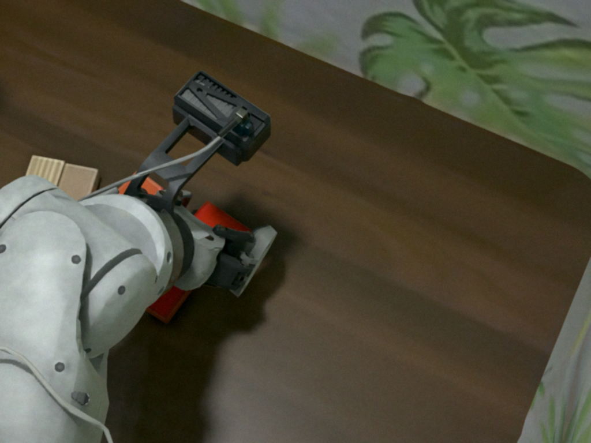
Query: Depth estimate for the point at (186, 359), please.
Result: Roughly 83.2 cm from the viewpoint.
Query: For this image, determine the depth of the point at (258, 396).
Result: The camera is 82.1 cm from the point at (258, 396).
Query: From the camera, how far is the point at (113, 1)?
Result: It's 99.0 cm away.
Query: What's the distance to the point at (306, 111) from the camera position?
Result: 94.5 cm.
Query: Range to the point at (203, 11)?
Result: Close to 99.0 cm.
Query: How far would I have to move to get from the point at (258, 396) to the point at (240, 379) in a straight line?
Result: roughly 2.0 cm
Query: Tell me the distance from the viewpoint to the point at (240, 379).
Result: Roughly 82.7 cm from the viewpoint.
